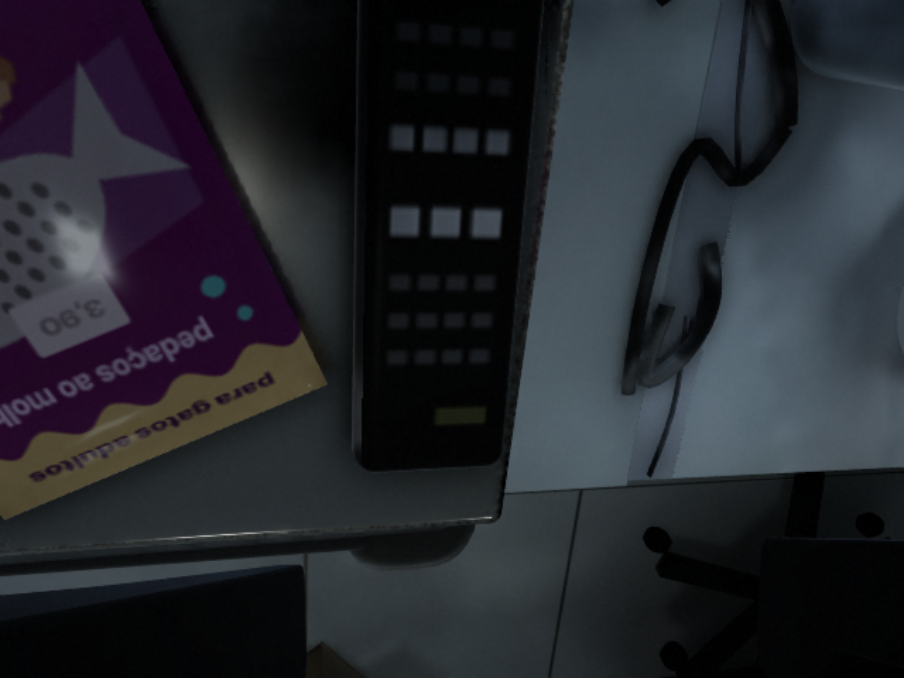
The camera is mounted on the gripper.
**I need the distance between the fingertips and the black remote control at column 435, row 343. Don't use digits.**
twelve centimetres

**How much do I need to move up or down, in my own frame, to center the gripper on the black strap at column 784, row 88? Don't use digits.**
twelve centimetres up

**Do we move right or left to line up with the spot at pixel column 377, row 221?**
left

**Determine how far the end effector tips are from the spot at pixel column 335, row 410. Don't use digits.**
fourteen centimetres

